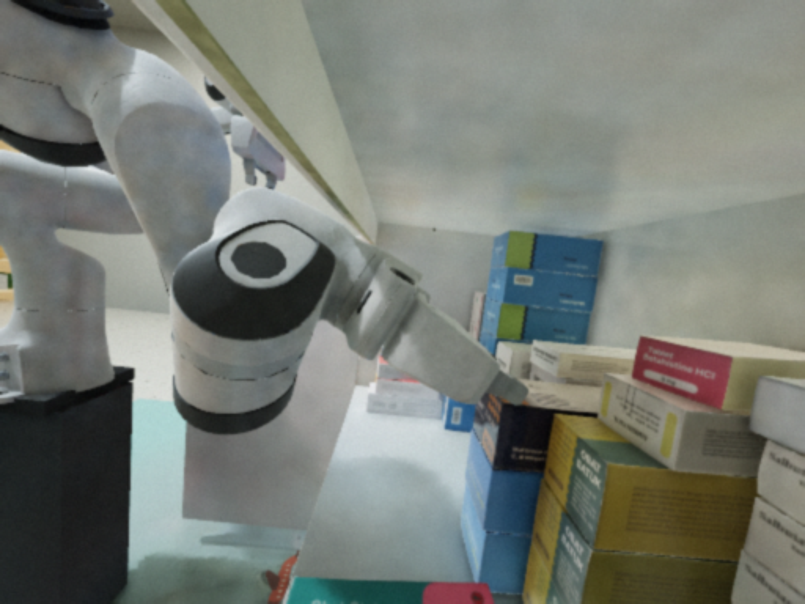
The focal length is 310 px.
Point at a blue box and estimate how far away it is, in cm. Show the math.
Location: (587, 258)
Edges: (545, 271), (548, 234)
Apparent span = √((548 − 545)² + (271 − 234)²) = 37 px
True span ≈ 6.3 cm
Distance = focal length × true span / apparent span = 310 × 6.3 / 37 = 52.8 cm
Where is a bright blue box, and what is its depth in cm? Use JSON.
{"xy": [497, 560], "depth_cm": 28.5}
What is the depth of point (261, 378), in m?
0.216
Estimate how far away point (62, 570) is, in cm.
53.6
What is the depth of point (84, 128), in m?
0.353
